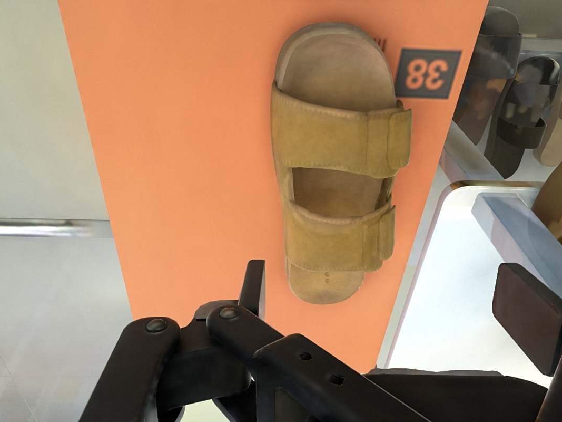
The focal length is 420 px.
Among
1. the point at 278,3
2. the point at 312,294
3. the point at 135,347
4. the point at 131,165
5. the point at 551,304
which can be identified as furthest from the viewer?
the point at 312,294

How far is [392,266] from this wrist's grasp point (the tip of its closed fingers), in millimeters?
251

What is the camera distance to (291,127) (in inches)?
10.76

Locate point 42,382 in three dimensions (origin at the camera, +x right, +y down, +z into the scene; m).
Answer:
(-0.794, 0.571, 1.401)

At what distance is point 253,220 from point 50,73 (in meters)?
0.663

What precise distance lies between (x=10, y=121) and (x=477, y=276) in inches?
35.70

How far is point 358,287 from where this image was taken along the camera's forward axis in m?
0.387

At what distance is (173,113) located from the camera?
0.308 meters

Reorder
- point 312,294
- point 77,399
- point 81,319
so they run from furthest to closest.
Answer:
point 77,399 → point 81,319 → point 312,294

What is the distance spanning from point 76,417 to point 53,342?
0.440 metres

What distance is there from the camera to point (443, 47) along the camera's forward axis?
28.6 cm

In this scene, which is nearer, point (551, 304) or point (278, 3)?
point (551, 304)

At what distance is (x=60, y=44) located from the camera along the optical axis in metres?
0.776

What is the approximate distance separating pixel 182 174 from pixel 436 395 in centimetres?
28.5

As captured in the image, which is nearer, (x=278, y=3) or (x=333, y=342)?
(x=278, y=3)

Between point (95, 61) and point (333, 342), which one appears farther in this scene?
point (333, 342)

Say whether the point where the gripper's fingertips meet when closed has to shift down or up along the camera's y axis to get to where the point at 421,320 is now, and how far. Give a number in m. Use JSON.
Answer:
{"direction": "down", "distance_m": 0.092}

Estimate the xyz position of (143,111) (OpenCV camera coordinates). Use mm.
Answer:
(-101, -73, 306)

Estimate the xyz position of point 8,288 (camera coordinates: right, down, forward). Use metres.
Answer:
(-0.739, 0.211, 1.140)

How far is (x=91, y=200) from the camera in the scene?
3.218 ft

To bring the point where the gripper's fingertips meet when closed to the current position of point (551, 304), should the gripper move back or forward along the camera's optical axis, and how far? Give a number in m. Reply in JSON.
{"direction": "back", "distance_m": 0.047}

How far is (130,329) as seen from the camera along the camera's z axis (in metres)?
0.104

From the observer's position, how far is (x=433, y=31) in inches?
11.01

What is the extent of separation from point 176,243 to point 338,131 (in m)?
0.192

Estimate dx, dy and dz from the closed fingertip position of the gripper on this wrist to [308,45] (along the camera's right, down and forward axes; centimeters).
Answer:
(-2.0, -12.6, 9.1)

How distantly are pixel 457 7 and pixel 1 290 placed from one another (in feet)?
4.203

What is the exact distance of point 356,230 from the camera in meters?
0.281
